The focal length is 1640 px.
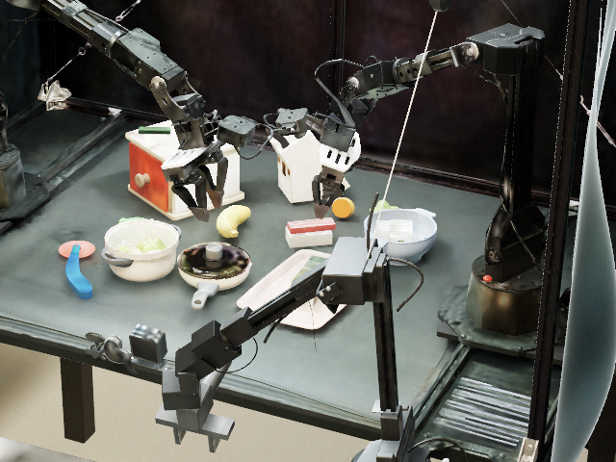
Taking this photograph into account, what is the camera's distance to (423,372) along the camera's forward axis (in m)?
2.390

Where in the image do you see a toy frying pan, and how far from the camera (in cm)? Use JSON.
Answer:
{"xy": [198, 298], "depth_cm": 248.5}

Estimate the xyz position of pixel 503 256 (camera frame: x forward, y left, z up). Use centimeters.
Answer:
(239.8, -28.6, -3.7)

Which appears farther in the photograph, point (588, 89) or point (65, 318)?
point (588, 89)

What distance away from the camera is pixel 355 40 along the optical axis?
2901 millimetres

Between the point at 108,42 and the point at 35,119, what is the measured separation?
0.678 meters

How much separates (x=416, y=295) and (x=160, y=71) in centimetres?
53.2

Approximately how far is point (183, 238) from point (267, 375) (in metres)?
0.440

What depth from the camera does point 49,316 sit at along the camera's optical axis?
2.509m

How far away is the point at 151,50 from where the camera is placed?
2.517m

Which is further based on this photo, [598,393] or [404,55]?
[404,55]

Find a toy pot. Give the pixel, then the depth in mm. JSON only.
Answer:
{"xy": [125, 231], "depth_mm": 2663}

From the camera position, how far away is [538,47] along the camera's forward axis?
229.8 centimetres

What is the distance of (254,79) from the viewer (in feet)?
9.906

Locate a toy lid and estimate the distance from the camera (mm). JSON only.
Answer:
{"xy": [233, 265], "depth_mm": 2578}

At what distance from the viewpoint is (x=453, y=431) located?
7.424 feet

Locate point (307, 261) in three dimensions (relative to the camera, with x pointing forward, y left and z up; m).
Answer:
(2.595, 0.001, -0.048)

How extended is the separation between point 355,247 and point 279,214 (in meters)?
0.893

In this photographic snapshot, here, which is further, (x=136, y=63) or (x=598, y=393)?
(x=136, y=63)

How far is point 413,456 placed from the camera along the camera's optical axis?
80.85 inches

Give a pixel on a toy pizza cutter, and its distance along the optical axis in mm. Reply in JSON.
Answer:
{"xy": [70, 251], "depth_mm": 2673}
